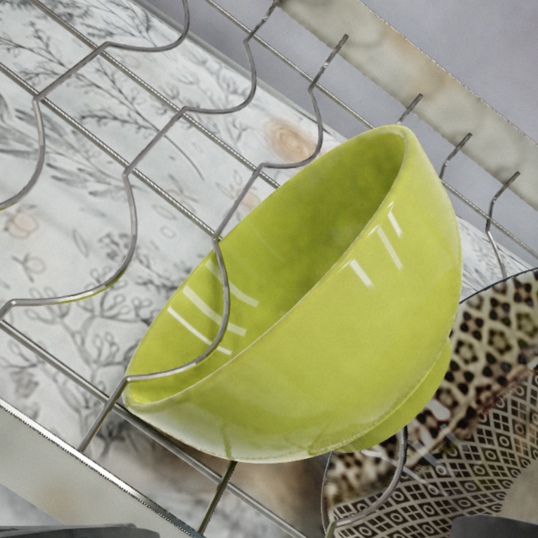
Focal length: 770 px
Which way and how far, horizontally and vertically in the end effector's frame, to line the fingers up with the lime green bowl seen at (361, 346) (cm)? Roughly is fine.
1 centimetre to the right and 2 centimetres down
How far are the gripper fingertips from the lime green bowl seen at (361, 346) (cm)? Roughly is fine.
9 centimetres
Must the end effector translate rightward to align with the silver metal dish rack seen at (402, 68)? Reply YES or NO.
YES
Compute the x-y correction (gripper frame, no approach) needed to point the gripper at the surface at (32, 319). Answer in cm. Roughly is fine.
9 centimetres to the left, 6 centimetres down
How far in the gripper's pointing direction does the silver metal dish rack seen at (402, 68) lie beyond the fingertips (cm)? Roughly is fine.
32 centimetres
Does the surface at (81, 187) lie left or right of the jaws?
left
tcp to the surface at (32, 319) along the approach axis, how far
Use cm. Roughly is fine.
16 centimetres
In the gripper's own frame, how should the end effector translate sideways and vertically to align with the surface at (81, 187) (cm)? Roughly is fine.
9 centimetres to the left, 3 centimetres down
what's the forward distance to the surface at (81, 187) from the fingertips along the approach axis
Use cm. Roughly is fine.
23 centimetres
